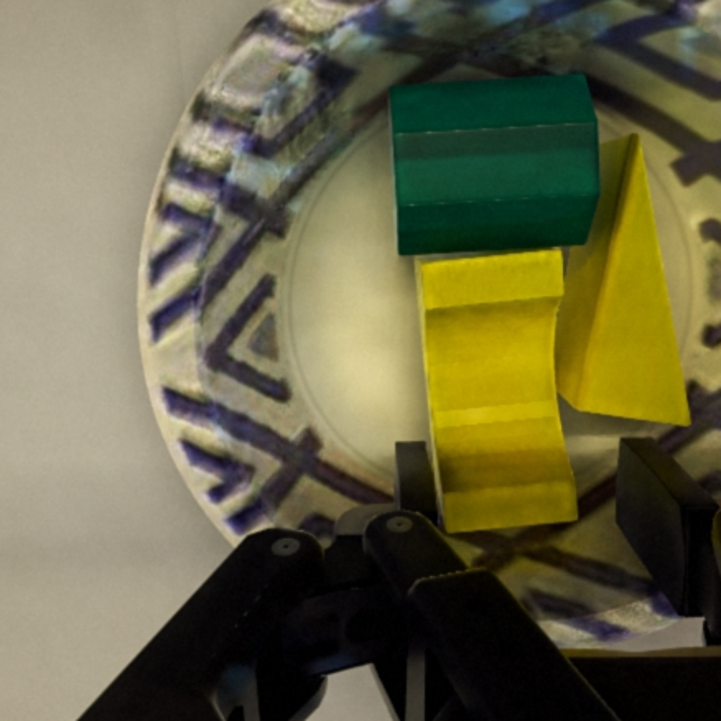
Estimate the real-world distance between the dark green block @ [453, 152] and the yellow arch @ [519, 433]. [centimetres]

6.5 cm.

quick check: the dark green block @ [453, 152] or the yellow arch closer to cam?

The dark green block.

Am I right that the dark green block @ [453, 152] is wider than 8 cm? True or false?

False.

